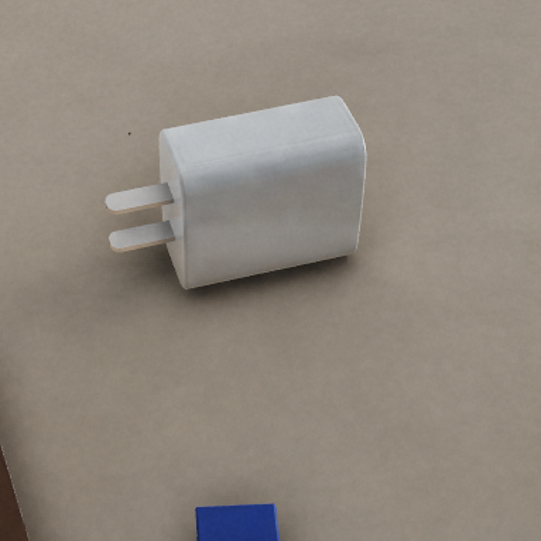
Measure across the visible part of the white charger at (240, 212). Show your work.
Physical size ~ 4.1 cm
Opposite edges: (221, 117), (253, 275)
Size in pixels = sqrt((253 - 221)**2 + (275 - 117)**2) = 161 px
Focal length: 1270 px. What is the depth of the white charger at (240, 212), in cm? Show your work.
Depth = focal length * physical size / size in pixels = 1270 * 4.1 / 161 = 32.3 cm
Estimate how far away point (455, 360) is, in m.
0.297
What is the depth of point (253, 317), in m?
0.311
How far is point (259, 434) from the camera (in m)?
0.285
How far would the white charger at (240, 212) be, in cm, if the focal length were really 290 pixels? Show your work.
Depth = focal length * physical size / size in pixels = 290 * 4.1 / 161 = 7.4 cm
